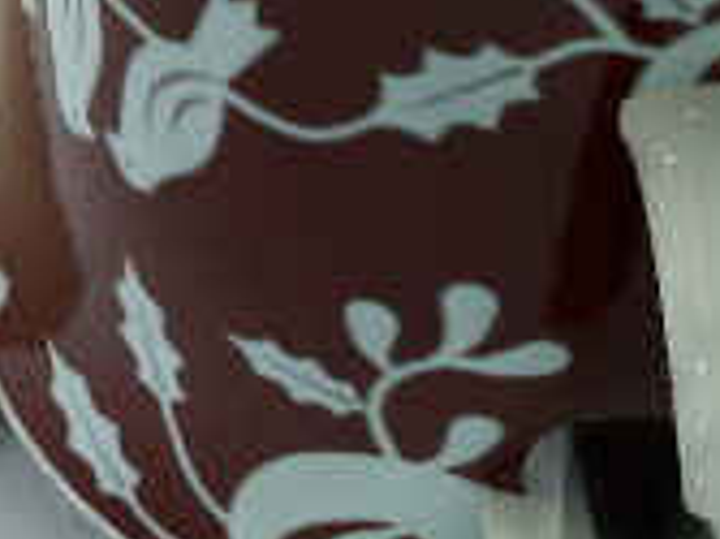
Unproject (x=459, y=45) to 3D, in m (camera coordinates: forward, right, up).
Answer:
(0.153, 0.006, 0.014)

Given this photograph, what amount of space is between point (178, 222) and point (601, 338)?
3.2 centimetres

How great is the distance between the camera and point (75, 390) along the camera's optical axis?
0.204 metres

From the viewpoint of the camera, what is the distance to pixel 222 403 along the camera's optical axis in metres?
0.190

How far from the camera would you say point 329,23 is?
0.157 metres

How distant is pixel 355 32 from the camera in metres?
0.156

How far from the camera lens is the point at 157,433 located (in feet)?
0.649

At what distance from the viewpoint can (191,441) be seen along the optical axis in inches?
7.69

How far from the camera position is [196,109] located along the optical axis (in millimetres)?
170

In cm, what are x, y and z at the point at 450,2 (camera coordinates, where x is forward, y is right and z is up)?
(15.0, 0.6, 1.7)

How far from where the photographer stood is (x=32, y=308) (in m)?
0.206

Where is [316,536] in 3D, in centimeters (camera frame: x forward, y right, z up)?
(19.6, -0.4, -2.2)

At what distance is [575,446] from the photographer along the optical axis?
0.162 meters
